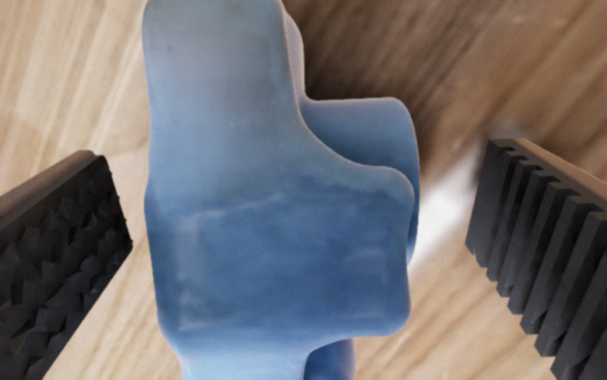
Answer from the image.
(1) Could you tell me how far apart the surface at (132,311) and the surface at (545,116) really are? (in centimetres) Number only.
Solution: 14.6
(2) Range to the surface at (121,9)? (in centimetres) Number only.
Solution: 10.7
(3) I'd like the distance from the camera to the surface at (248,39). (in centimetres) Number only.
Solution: 4.5
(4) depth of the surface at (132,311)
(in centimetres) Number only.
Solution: 13.3
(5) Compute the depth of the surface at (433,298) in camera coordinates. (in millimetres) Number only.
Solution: 98
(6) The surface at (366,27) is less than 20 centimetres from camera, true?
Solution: yes
